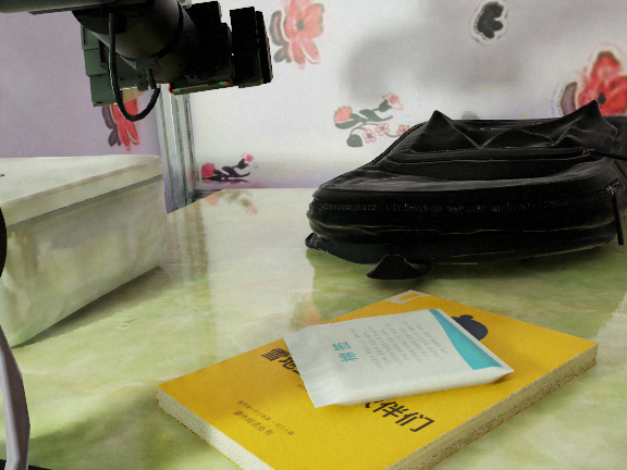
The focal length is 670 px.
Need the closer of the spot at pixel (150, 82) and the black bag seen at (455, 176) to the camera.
The spot at pixel (150, 82).
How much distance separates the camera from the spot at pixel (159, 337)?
469 millimeters.
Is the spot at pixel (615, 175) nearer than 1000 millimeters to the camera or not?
Yes.
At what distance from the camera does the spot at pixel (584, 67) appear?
867 millimeters.
